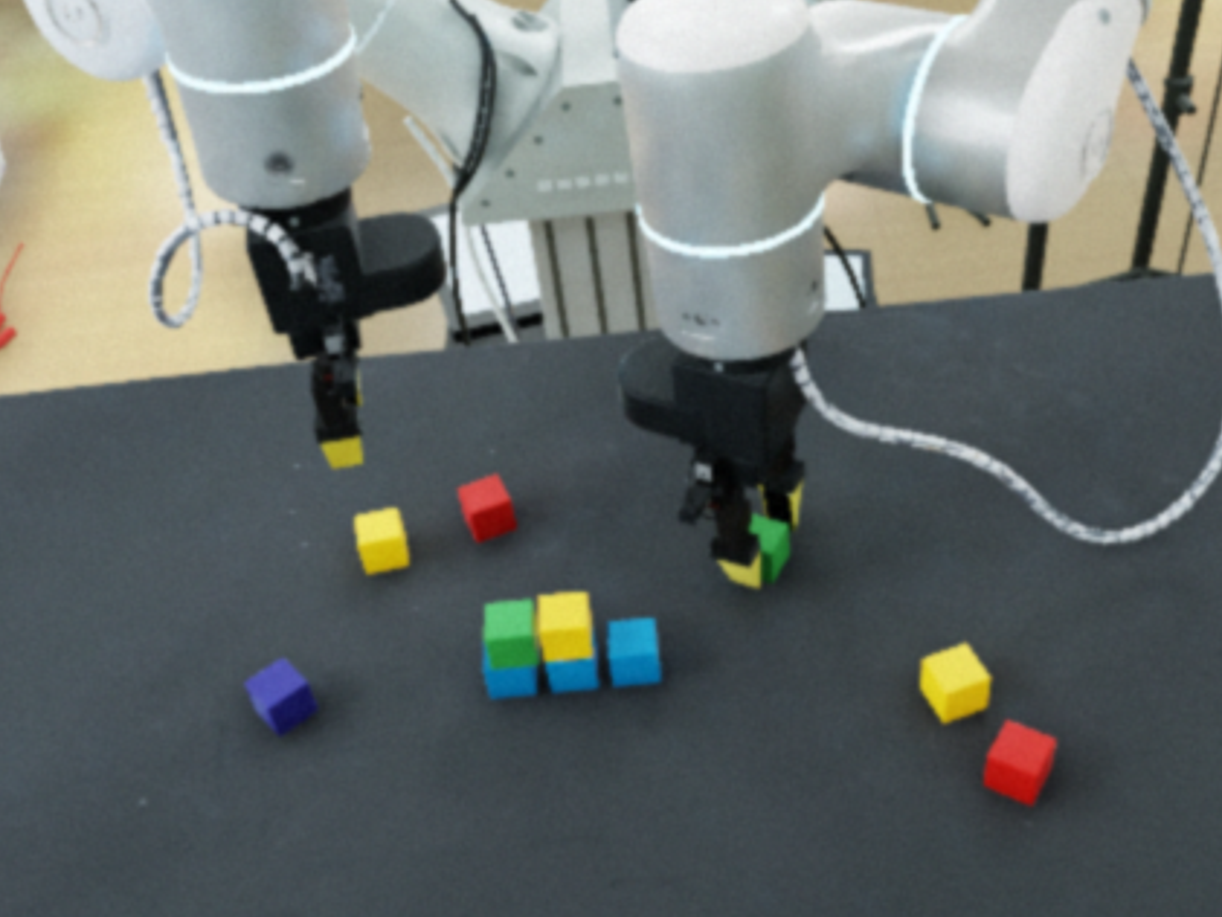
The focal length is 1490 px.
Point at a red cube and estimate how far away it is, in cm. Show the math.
Pixel: (1023, 747)
Edges: (1005, 794), (1033, 729)
Apparent size = √((1033 − 1005)² + (794 − 729)²) = 71 px
True size ≈ 4.1 cm
Distance from the camera = focal length × true size / apparent size = 1490 × 4.1 / 71 = 86.0 cm
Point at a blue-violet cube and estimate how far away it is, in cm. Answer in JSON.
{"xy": [280, 703], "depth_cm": 93.1}
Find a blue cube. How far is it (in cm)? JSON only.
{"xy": [637, 663], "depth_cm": 93.3}
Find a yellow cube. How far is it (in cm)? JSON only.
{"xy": [570, 613], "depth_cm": 91.7}
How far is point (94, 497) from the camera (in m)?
1.12
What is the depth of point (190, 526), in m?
1.09
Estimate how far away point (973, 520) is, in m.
1.02
